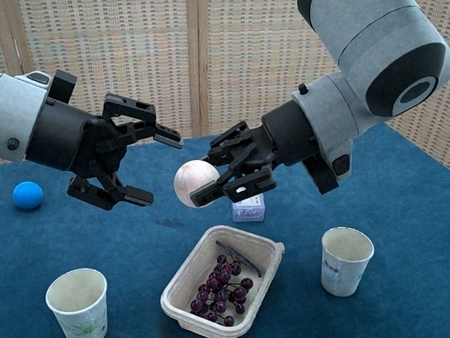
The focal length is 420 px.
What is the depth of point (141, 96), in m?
1.313
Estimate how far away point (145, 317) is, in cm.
59.6
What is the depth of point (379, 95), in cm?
42.0
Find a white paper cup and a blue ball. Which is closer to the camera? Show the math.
White paper cup: at (345, 243), depth ~ 64.7 cm
Blue ball: at (32, 192), depth ~ 77.2 cm
Comparison: 64.7 < 77.2
Answer: white paper cup
